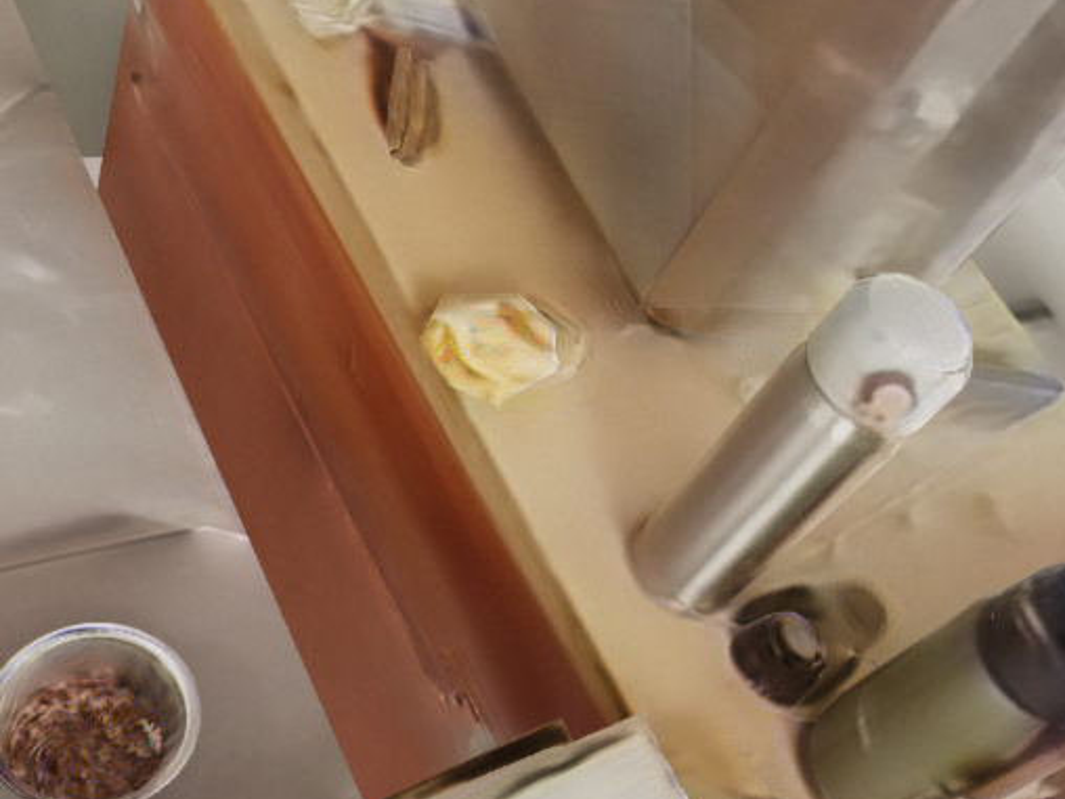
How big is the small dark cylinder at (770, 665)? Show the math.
True size ≈ 5.3 cm
Edges: (735, 683), (823, 639)
Size in pixels = √((823 − 735)² + (683 − 639)²) = 98 px
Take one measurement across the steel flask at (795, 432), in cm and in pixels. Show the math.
True size ≈ 6.4 cm
Edges: (756, 394), (853, 490)
Size in pixels = √((853 − 756)² + (490 − 394)²) = 136 px
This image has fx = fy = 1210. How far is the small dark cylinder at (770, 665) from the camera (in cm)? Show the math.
Depth = focal length × true size / size in pixels = 1210 × 5.3 / 98 = 65.4 cm
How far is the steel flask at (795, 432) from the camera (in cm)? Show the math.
Depth = focal length × true size / size in pixels = 1210 × 6.4 / 136 = 56.9 cm
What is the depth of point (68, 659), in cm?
52.0
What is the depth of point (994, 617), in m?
0.54
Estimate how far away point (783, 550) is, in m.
0.61
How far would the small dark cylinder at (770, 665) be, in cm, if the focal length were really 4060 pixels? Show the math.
Depth = focal length × true size / size in pixels = 4060 × 5.3 / 98 = 219.6 cm
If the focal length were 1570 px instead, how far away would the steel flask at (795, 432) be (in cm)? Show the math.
Depth = focal length × true size / size in pixels = 1570 × 6.4 / 136 = 73.9 cm
